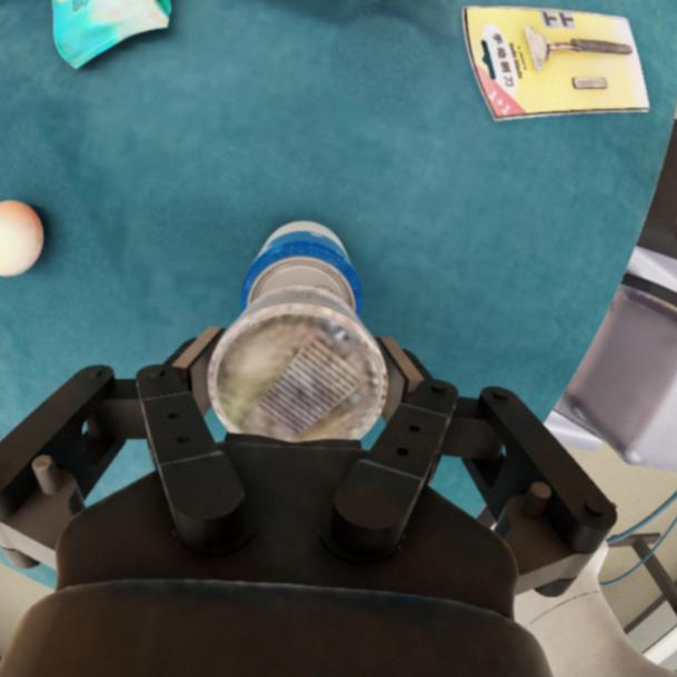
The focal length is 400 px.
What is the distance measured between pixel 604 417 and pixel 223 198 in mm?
540

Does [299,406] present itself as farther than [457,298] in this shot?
No

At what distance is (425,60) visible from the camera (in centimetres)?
25.2

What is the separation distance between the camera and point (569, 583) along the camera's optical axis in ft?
0.227

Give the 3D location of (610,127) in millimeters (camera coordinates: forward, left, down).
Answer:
(275, -254, -187)

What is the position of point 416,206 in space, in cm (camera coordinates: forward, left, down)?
(29.7, -6.1, -10.2)

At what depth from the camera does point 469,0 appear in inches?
9.07

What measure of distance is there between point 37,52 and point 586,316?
0.564 metres

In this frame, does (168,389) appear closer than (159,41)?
Yes

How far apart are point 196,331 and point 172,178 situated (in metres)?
0.128

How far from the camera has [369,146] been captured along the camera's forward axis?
0.277 metres

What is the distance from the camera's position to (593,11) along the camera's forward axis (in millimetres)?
230

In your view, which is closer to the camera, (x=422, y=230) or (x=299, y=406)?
(x=299, y=406)

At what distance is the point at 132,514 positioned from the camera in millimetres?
61

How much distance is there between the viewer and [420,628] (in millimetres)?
26

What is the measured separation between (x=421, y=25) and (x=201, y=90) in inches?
6.99

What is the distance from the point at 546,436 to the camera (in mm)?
92
